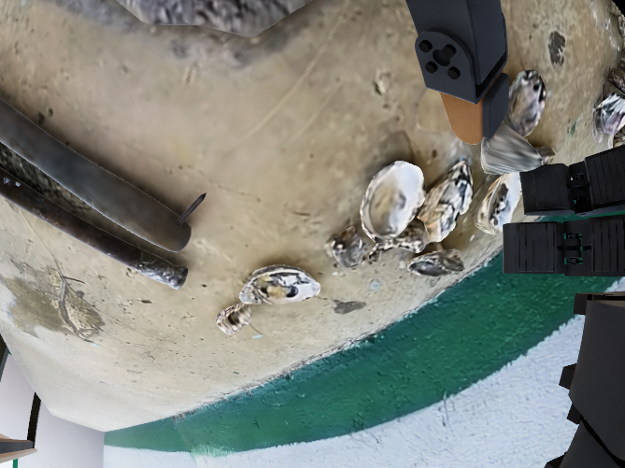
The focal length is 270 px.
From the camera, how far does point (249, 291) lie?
0.719 feet

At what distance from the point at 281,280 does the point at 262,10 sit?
187mm

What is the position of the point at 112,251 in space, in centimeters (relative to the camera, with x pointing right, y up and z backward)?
(-14.1, -1.1, -15.5)

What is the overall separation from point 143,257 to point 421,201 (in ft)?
0.645

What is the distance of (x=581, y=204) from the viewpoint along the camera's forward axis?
8.5cm

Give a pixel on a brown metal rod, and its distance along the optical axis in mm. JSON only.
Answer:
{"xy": [96, 236], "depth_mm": 148}

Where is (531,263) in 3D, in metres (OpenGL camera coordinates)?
(0.095, -0.012, -0.091)

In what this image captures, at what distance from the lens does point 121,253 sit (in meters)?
0.159

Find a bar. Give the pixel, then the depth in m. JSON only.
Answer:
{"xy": [164, 234], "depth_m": 0.146}

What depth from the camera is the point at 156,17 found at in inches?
2.93

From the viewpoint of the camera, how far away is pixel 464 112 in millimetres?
84

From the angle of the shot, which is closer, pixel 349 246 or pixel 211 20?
pixel 211 20

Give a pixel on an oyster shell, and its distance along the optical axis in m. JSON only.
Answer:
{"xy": [394, 196], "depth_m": 0.172}

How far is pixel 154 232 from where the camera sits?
14.2cm

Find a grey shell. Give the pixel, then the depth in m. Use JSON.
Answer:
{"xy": [499, 152], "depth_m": 0.096}

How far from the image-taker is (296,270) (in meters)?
0.205

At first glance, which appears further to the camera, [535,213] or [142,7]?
[535,213]

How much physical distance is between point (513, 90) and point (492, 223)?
10.9 centimetres

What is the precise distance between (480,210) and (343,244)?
0.382 ft

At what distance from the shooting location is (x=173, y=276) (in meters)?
0.183
